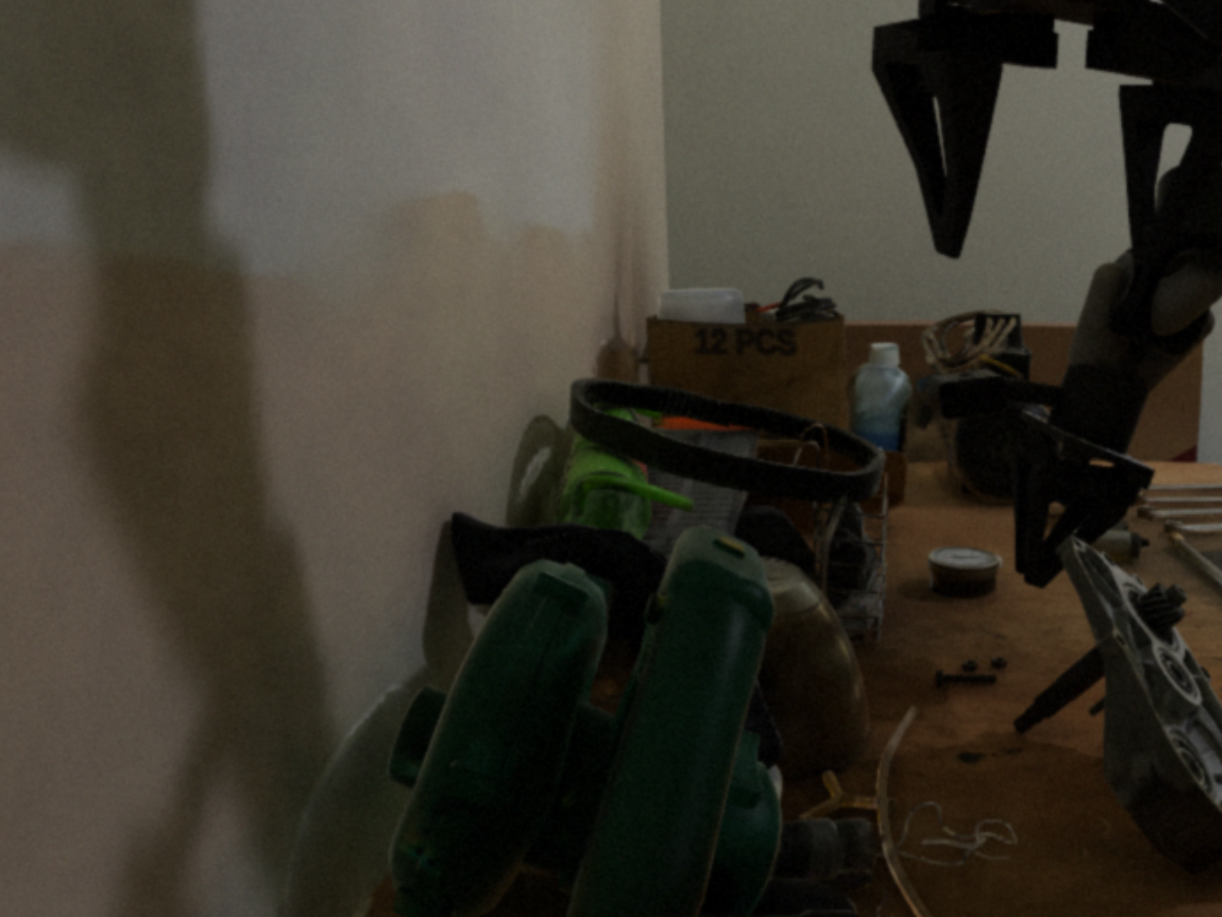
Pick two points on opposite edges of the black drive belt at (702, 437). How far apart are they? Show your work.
Real size ≈ 22.2 cm
Endpoints: (570, 409), (880, 475)
Size in the image = sqrt((880 - 570)^2 + (475 - 409)^2) = 317 px
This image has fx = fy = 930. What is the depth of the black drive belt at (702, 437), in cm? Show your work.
Distance = focal length * real size / size in the image = 930 * 22.2 / 317 = 65.1 cm
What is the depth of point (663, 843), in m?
0.229
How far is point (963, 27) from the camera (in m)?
0.302
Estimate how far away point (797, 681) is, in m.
0.481
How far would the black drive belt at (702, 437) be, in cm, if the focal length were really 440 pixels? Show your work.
Distance = focal length * real size / size in the image = 440 * 22.2 / 317 = 30.8 cm
